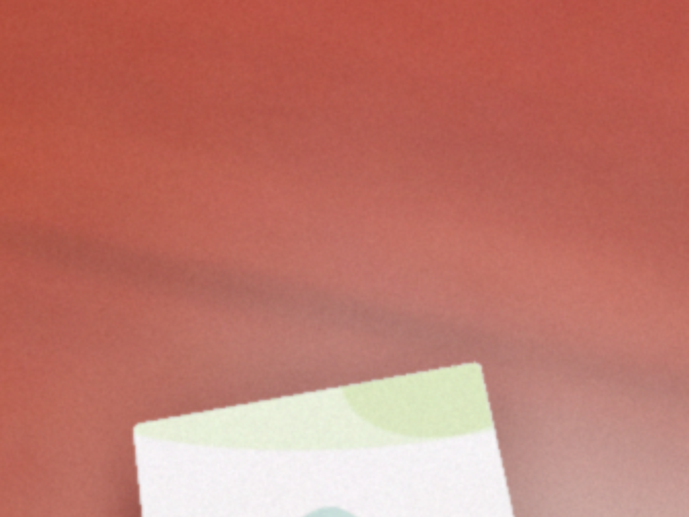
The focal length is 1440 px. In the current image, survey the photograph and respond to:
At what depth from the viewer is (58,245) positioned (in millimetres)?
158

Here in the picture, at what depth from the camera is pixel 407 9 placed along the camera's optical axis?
0.168 meters

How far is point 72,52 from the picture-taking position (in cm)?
16.8

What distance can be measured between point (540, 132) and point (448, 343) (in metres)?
0.027

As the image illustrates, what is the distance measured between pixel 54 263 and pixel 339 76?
3.9 centimetres

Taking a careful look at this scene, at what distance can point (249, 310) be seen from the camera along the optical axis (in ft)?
0.505

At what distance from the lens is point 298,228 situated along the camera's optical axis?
0.516ft

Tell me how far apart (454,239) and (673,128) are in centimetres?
2.8

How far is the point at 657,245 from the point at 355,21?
44 millimetres

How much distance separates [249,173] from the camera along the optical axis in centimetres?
16.0

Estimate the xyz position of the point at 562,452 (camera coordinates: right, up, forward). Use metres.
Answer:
(0.022, -0.019, 0.146)

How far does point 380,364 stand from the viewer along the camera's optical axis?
0.494 ft

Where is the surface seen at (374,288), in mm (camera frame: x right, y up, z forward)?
(3, -3, 154)

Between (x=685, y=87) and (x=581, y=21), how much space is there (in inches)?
0.56

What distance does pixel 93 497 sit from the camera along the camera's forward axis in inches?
5.78

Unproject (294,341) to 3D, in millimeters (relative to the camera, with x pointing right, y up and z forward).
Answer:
(-5, -9, 152)

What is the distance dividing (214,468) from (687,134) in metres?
0.071

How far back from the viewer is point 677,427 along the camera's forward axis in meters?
0.146
